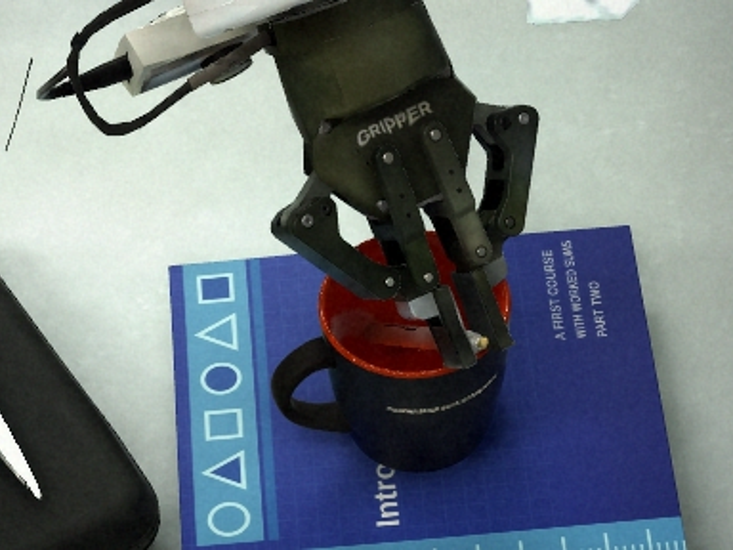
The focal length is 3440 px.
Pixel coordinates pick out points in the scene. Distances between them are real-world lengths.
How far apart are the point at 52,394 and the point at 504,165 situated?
262mm

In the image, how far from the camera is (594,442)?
5.406ft

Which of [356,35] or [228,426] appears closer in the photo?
[356,35]

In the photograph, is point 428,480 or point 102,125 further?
point 428,480

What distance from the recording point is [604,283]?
67.44 inches

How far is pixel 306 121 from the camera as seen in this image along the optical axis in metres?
1.51

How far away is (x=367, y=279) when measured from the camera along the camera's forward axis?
59.56 inches

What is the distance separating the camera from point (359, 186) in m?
1.51

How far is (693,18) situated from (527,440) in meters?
0.34

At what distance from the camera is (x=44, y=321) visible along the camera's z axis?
1.76 metres

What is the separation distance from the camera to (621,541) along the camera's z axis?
160.9 centimetres

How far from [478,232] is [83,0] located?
44.8cm

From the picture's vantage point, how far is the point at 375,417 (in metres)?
1.60

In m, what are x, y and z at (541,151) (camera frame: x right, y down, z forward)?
(0.092, -0.065, 1.821)

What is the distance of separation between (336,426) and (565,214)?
22.6 centimetres

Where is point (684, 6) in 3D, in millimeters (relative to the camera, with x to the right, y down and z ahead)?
(174, -147, 1889)
